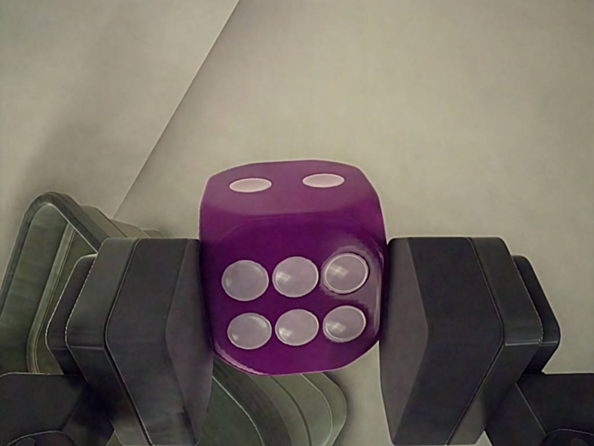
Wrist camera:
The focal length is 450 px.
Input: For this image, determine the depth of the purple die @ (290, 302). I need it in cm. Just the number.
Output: 8.6
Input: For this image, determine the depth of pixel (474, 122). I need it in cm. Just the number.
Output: 15.2
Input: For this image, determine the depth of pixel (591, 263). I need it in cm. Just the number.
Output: 13.0
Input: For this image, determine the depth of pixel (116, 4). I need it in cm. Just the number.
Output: 18.6
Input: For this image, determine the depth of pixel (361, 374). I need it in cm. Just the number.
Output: 17.0
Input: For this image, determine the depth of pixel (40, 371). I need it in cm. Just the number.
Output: 22.9
